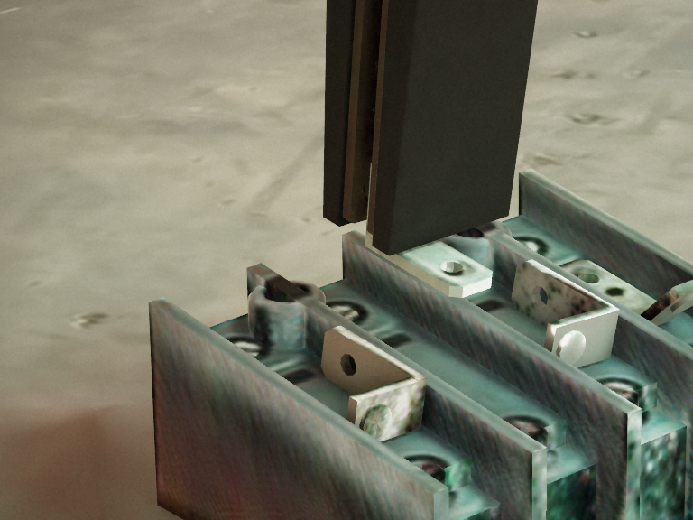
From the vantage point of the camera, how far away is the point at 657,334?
529 mm

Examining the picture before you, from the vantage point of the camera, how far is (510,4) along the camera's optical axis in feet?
1.666

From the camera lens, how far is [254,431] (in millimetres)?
515

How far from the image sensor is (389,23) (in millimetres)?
500

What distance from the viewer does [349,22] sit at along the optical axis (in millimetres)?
508

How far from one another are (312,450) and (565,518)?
0.043 metres

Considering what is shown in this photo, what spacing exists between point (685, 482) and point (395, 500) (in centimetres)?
6.3

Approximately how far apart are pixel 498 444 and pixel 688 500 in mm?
47

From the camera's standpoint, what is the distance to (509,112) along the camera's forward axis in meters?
0.519

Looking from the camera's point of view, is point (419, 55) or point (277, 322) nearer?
point (419, 55)

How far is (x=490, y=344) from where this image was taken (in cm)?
52.9

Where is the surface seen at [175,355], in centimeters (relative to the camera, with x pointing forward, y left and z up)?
(52.7, 2.8, -1.5)

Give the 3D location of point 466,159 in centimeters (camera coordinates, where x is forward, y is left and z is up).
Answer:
(51.8, -1.9, 1.6)

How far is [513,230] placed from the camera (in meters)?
0.574

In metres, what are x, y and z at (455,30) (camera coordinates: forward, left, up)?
(0.502, -0.017, 0.035)

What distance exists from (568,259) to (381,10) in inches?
3.03

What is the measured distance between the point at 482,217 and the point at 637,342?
0.108 ft

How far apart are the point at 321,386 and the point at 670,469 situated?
5.8cm

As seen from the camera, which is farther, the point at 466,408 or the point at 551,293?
the point at 551,293

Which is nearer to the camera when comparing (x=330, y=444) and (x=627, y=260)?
(x=330, y=444)

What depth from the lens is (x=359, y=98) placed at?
0.513 metres
